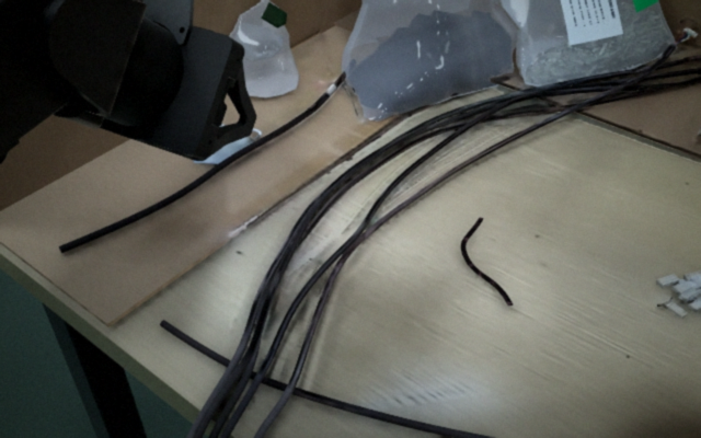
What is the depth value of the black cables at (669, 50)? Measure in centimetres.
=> 75.3
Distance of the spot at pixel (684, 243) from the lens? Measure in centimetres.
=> 58.0
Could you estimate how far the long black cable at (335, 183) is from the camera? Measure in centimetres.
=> 62.8
